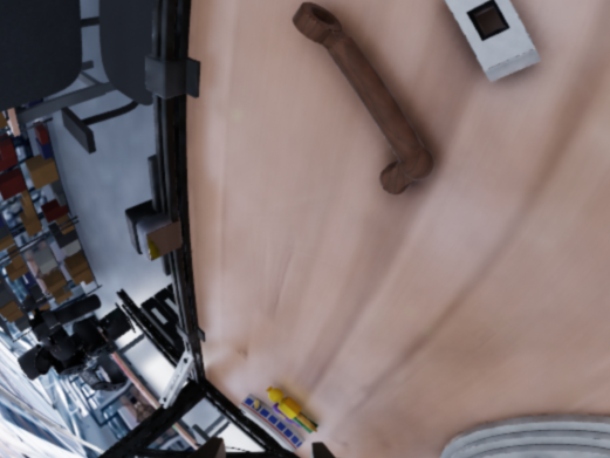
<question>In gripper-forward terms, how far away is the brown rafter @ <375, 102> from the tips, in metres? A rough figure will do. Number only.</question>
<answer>0.05</answer>
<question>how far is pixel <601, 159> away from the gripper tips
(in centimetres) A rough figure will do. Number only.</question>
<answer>17</answer>
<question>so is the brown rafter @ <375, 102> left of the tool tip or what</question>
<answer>no</answer>
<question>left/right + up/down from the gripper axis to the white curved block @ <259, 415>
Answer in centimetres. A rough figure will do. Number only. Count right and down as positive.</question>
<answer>-4, 26</answer>
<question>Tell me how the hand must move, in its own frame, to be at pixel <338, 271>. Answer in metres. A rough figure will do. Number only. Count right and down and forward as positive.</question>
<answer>0.04, -0.03, 0.12</answer>
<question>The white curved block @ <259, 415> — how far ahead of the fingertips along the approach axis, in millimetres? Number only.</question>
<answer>295</answer>
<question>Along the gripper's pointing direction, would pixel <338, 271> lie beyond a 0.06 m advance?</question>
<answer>yes</answer>
